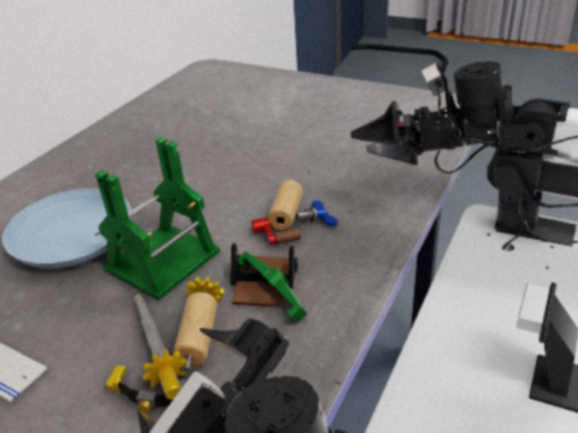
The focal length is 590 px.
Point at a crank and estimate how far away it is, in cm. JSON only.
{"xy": [259, 227], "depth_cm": 92.2}
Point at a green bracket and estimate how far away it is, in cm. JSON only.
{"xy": [264, 270], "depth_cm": 80.8}
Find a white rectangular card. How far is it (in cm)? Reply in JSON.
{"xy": [0, 377], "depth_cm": 71.8}
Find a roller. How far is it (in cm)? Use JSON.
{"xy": [290, 190], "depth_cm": 96.0}
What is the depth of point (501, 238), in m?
0.89
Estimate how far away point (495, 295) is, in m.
0.79
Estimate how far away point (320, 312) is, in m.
0.79
